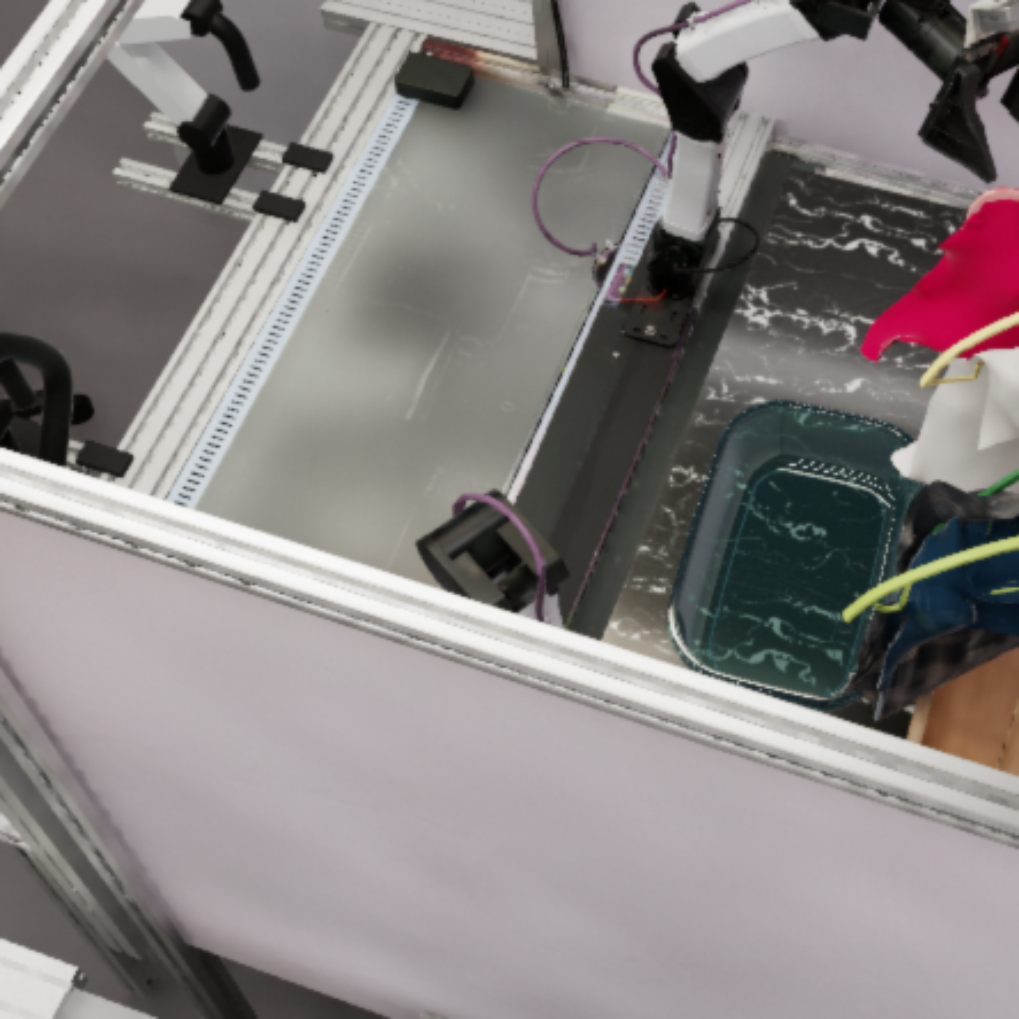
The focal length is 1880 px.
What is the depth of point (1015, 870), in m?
1.118
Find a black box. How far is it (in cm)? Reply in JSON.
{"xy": [441, 74], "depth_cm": 261.6}
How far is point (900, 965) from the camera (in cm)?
132.2
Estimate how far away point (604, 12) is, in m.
2.553
